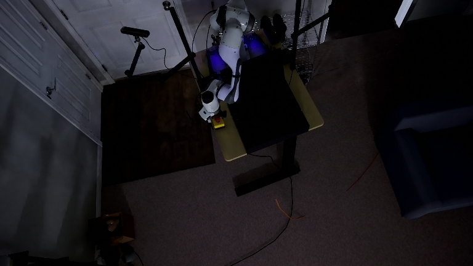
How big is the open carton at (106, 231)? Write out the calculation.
Real size ≈ 38.5 cm
Endpoints: (89, 236), (134, 225)
Size in pixels = √((134 − 89)² + (236 − 225)²) = 46 px
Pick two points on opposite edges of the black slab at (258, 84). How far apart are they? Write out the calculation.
Real size ≈ 41.9 cm
Endpoints: (249, 59), (273, 123)
Size in pixels = √((273 − 249)² + (123 − 59)²) = 68 px
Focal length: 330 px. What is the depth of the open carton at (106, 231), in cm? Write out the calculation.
Depth = focal length × real size / size in pixels = 330 × 38.5 / 46 = 276.2 cm
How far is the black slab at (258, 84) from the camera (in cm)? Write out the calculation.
Depth = focal length × real size / size in pixels = 330 × 41.9 / 68 = 203.3 cm
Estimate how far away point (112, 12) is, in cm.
290.0
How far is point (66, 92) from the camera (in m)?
2.974
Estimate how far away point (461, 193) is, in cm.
254.3
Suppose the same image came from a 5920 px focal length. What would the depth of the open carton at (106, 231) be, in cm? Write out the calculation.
Depth = focal length × real size / size in pixels = 5920 × 38.5 / 46 = 4954.8 cm
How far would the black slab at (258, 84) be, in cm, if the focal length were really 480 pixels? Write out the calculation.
Depth = focal length × real size / size in pixels = 480 × 41.9 / 68 = 295.8 cm
